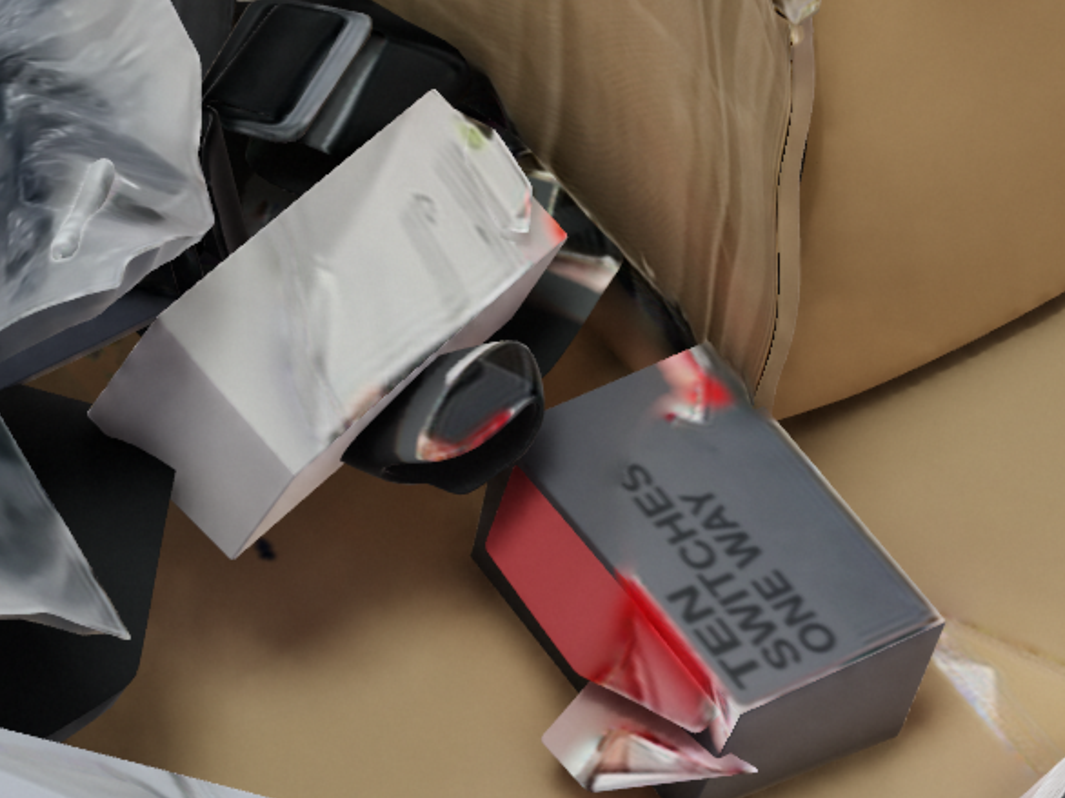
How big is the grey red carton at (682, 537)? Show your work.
Real span ≈ 9.3 cm
Opposite edges: (615, 380), (785, 779)
Span in the image = √((785 - 615)² + (779 - 380)²) = 434 px
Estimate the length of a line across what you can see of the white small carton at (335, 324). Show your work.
Real span ≈ 4.3 cm
Opposite edges: (256, 232), (396, 394)
Span in the image = √((396 - 256)² + (394 - 232)²) = 214 px
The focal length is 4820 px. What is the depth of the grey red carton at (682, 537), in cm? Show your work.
Depth = focal length · real span / span in the image = 4820 · 9.3 / 434 = 103.3 cm
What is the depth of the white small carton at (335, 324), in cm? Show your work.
Depth = focal length · real span / span in the image = 4820 · 4.3 / 214 = 96.9 cm
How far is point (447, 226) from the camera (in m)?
1.00
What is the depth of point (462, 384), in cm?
98.4
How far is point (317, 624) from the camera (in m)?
1.03
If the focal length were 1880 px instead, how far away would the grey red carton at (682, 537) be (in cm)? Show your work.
Depth = focal length · real span / span in the image = 1880 · 9.3 / 434 = 40.3 cm
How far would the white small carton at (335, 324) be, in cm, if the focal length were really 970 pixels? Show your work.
Depth = focal length · real span / span in the image = 970 · 4.3 / 214 = 19.5 cm
